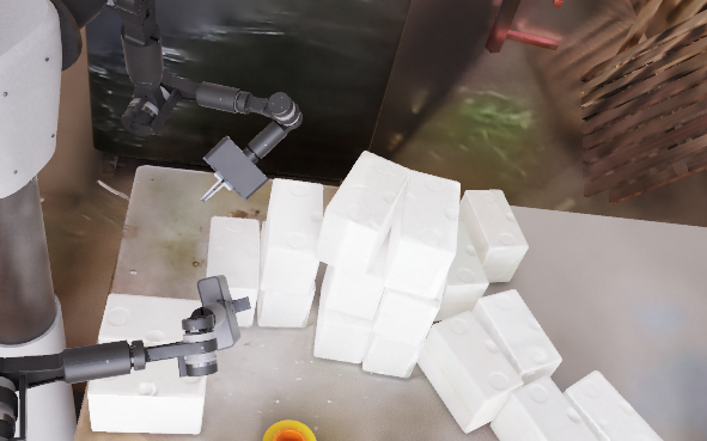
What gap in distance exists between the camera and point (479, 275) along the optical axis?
6.124 feet

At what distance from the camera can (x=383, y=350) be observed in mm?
1719

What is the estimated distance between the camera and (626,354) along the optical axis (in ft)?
6.52

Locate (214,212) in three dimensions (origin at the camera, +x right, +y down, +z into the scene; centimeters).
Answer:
(-38.1, -2.3, 204.2)

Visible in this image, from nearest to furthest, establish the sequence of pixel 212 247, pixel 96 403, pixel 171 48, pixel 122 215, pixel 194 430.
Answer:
pixel 96 403, pixel 194 430, pixel 212 247, pixel 171 48, pixel 122 215

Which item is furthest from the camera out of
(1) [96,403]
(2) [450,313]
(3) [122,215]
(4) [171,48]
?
(3) [122,215]

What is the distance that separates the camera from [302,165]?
3110 mm

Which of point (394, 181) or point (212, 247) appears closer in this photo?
point (394, 181)

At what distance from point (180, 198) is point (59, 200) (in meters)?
1.16

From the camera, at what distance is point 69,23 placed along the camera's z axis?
50.75 inches

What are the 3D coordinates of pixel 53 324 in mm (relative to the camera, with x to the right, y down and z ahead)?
(-667, 231, 1668)

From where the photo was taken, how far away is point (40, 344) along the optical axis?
1.65m

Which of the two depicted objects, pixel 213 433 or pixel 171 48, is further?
pixel 171 48

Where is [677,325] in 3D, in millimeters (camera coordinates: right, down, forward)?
(939, 305, 2097)

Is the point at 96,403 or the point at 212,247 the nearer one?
the point at 96,403

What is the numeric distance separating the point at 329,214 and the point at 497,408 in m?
0.62

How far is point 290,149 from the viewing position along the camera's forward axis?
3043 mm

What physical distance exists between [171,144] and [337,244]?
165.4cm

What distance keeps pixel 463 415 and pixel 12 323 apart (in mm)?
1004

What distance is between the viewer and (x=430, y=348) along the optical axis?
5.777ft

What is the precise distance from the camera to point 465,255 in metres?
1.91

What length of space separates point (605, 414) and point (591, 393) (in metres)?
0.06

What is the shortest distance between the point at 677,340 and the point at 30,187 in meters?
1.71
